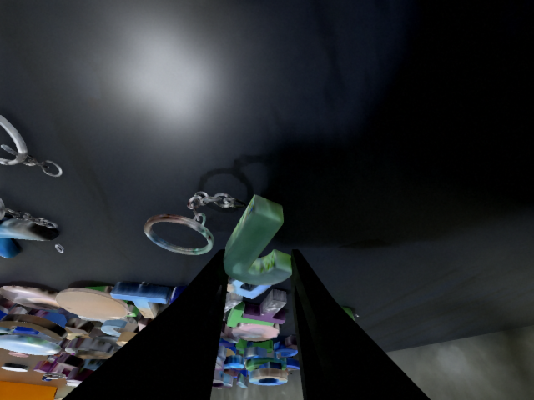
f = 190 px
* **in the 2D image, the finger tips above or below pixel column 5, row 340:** above
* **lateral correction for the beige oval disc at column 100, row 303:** 13.9 centimetres left
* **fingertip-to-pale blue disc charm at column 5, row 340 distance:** 29.4 centimetres
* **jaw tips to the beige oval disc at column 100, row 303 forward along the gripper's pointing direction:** 2.5 centimetres
